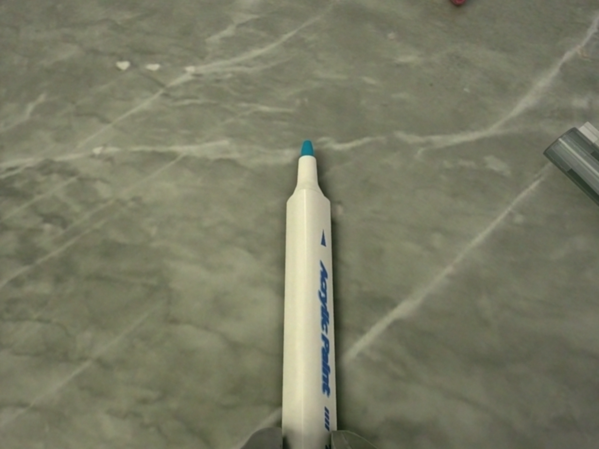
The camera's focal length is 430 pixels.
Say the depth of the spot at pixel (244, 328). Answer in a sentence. The spot at pixel (244, 328) appears at a camera distance of 12 centimetres.
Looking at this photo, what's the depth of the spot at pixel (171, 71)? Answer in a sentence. From the viewpoint of this photo, the spot at pixel (171, 71) is 15 centimetres away.
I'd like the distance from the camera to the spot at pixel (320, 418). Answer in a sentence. The camera sees the spot at pixel (320, 418) at a depth of 10 centimetres.
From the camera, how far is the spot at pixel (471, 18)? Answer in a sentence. The z-distance from the camera to the spot at pixel (471, 18) is 16 centimetres.
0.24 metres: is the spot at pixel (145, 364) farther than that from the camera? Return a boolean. False
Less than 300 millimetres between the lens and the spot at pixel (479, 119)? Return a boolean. True
